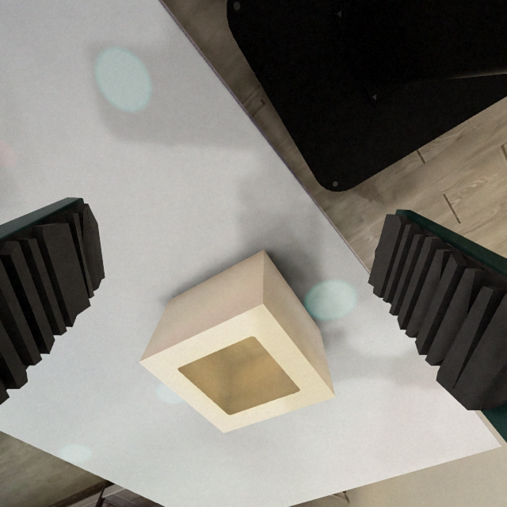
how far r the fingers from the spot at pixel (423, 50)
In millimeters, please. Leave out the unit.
425
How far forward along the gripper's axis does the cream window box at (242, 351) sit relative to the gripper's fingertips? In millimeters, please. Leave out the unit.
88
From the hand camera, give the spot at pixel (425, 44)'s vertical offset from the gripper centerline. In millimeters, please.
up: 112
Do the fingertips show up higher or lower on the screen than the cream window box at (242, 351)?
higher
